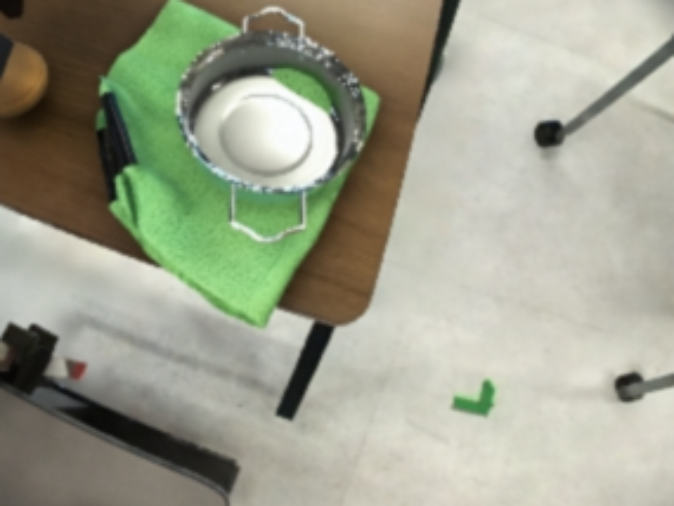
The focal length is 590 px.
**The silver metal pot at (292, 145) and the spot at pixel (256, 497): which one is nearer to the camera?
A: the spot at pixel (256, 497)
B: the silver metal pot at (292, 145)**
B

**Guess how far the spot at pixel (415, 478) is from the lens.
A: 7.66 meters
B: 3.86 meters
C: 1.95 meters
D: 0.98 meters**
D

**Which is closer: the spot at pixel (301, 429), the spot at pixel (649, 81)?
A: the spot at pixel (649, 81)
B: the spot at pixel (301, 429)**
B

